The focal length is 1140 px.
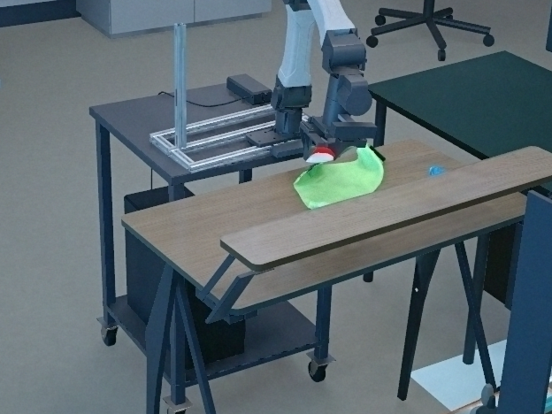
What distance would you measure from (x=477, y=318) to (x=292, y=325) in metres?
0.59

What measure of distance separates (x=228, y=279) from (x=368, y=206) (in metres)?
0.29

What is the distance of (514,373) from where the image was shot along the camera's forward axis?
67.07 inches

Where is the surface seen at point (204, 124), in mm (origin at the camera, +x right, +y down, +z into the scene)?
(-170, -197, 2719)

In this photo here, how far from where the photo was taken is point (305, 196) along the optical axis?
2.42m

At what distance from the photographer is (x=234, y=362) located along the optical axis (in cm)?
286.9

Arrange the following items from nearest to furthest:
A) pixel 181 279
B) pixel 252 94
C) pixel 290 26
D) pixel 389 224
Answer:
pixel 389 224 < pixel 181 279 < pixel 290 26 < pixel 252 94

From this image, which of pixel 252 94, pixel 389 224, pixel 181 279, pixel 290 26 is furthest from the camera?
pixel 252 94

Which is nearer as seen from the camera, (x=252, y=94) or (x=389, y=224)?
(x=389, y=224)

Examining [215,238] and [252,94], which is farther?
[252,94]

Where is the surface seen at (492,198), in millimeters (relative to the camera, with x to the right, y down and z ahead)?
(414, -16, 2181)

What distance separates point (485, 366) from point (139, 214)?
2.947 feet

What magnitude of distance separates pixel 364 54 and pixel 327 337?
95.2 cm

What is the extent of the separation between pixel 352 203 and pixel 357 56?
0.33m

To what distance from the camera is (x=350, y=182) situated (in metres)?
2.49

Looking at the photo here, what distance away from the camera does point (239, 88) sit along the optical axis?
294.2 cm

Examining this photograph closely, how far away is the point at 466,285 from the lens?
2627mm

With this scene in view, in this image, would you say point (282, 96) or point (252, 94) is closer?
point (282, 96)

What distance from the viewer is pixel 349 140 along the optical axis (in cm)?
232.2

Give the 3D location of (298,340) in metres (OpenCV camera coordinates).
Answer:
(0.059, 0.347, 2.969)

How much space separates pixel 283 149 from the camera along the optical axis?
2.63 metres

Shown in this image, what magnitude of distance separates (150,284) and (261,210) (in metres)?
0.65

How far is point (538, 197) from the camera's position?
157.5 centimetres
